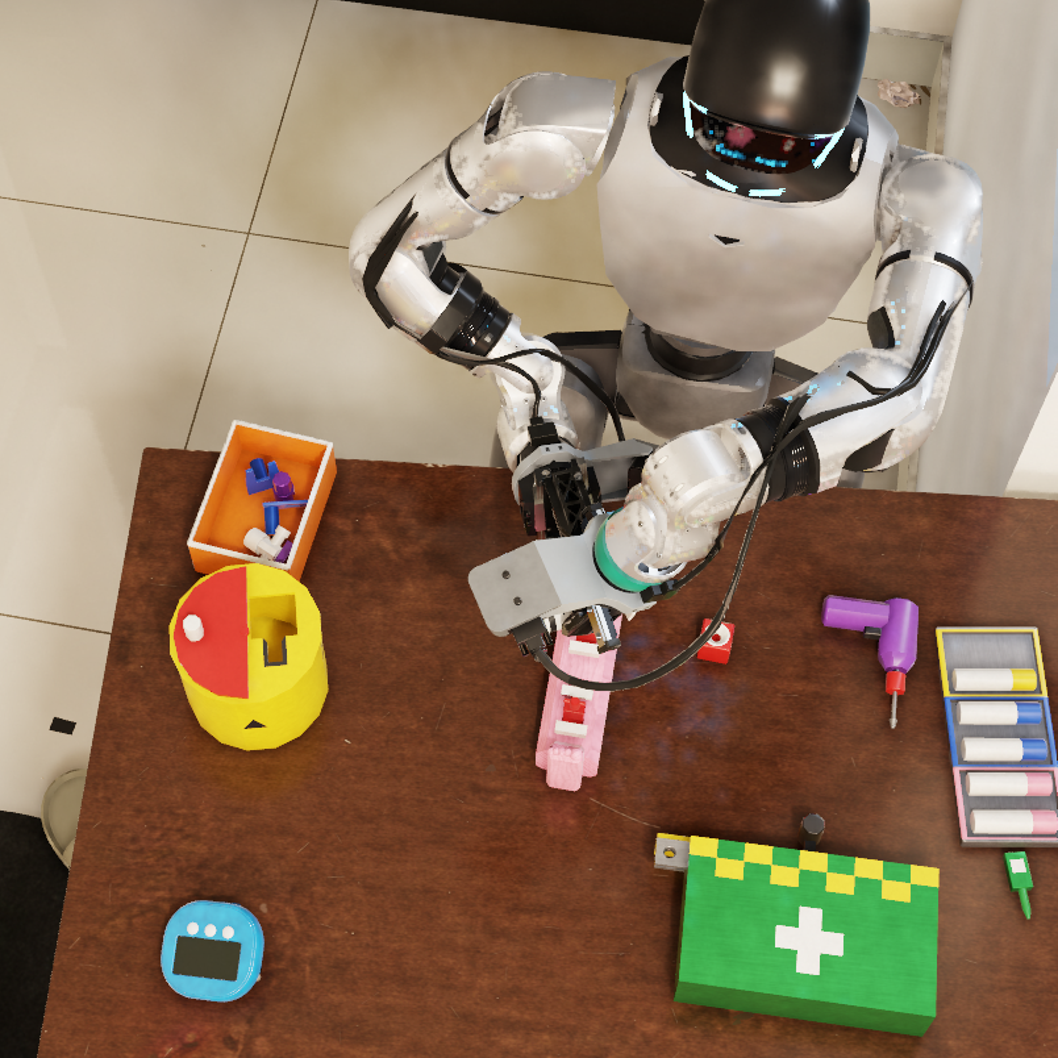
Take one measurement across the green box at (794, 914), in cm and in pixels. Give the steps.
True span ≈ 18.2 cm
Edge pixels: (681, 898), (936, 935)
Span in pixels = √((936 − 681)² + (935 − 898)²) = 258 px
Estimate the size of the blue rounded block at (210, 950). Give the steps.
True span ≈ 7.7 cm
Edge pixels: (162, 946), (263, 955)
Span in pixels = √((263 − 162)² + (955 − 946)²) = 101 px
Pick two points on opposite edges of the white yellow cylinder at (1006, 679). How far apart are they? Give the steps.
True span ≈ 6.4 cm
Edge pixels: (952, 679), (1036, 679)
Span in pixels = 1036 − 952 = 84 px
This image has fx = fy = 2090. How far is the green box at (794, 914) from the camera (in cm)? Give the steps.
Depth = focal length × true span ÷ span in pixels = 2090 × 18.2 ÷ 258 = 147.4 cm
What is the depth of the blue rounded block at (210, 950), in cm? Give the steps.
Depth = focal length × true span ÷ span in pixels = 2090 × 7.7 ÷ 101 = 159.3 cm
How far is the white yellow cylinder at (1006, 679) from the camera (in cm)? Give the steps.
Depth = focal length × true span ÷ span in pixels = 2090 × 6.4 ÷ 84 = 159.2 cm
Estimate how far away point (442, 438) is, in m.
2.65
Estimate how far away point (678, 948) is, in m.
1.55
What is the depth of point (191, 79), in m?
2.97
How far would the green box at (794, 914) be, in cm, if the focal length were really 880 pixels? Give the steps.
Depth = focal length × true span ÷ span in pixels = 880 × 18.2 ÷ 258 = 62.1 cm
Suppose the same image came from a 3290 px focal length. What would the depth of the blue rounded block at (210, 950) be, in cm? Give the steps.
Depth = focal length × true span ÷ span in pixels = 3290 × 7.7 ÷ 101 = 250.8 cm
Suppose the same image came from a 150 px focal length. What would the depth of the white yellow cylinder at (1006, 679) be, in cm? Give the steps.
Depth = focal length × true span ÷ span in pixels = 150 × 6.4 ÷ 84 = 11.4 cm
